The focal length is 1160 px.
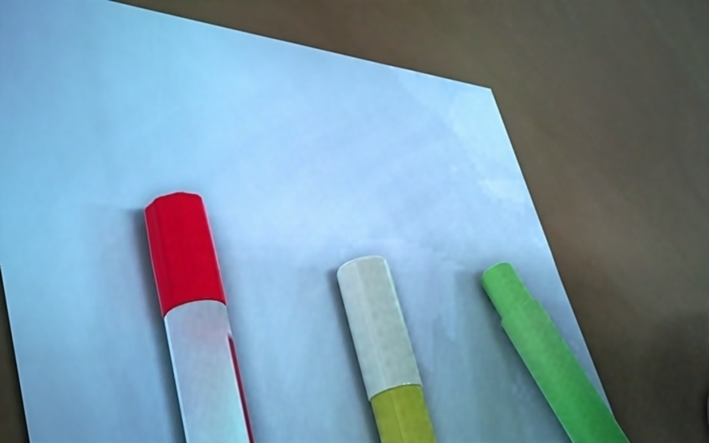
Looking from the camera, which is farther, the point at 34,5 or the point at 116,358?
the point at 34,5

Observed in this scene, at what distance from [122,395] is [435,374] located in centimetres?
10.7

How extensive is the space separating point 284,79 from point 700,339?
205 millimetres

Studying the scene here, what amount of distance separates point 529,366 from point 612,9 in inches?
9.96

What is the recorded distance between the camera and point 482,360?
0.359m

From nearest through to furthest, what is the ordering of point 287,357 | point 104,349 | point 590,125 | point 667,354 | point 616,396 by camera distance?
1. point 104,349
2. point 287,357
3. point 616,396
4. point 667,354
5. point 590,125

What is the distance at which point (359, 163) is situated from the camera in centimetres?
36.6

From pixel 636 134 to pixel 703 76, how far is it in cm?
10.0

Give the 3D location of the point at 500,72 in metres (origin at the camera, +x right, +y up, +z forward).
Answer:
(0.057, 0.058, 0.456)

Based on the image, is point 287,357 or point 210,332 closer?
point 210,332

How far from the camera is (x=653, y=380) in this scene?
0.420m

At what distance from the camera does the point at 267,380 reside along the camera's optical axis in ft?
0.979

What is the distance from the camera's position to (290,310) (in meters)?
0.316

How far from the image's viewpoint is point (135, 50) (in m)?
0.325

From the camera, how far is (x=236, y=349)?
297 mm

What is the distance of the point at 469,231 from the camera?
387 mm

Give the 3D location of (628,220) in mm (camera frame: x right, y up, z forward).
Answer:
(110, 0, 465)
